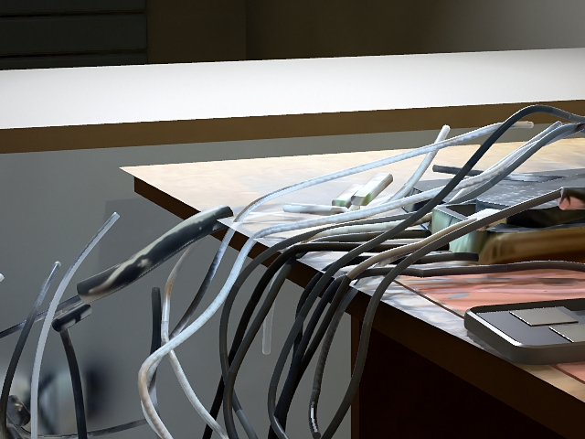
Depth estimate for the dark cable near (495, 134), please. Measure in centimeters. Just the number.
77.6
What is the distance between the camera and the point at (397, 41) (centimeters)? Just the number.
226.1
how much further back is the point at (42, 106) compared to the point at (438, 181)
Measure in centimeters. Just the number.
28.6
